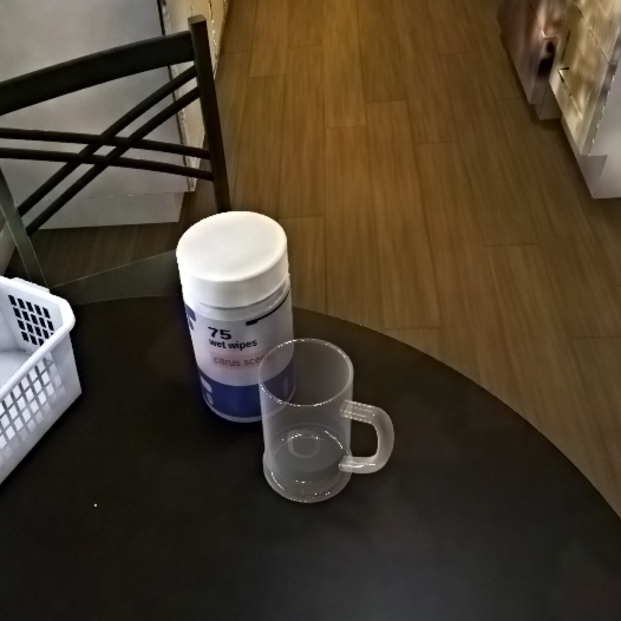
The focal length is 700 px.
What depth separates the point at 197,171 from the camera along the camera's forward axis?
56.49 inches

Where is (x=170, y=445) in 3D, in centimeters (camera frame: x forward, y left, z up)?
(76.1, 15.8, -15.3)

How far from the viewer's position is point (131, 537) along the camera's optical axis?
2.210ft

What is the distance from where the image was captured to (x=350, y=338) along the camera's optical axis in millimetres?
882

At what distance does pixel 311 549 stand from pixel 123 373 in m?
0.332

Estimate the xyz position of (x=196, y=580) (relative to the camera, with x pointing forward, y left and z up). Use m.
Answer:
(0.640, 0.109, -0.261)

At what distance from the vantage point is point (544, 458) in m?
0.748

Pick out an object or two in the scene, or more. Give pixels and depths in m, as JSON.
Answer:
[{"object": "dark chair", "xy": [87, 72], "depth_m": 1.243}, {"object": "white canister", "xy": [216, 267], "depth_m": 0.661}, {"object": "clear mug", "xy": [311, 412], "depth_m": 0.614}]

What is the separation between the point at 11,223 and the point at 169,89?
1.260 ft

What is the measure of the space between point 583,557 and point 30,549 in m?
0.535

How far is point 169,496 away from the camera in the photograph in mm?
711

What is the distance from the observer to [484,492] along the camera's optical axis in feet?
2.353

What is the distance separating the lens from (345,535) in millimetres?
679

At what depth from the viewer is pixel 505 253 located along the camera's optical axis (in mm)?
2199
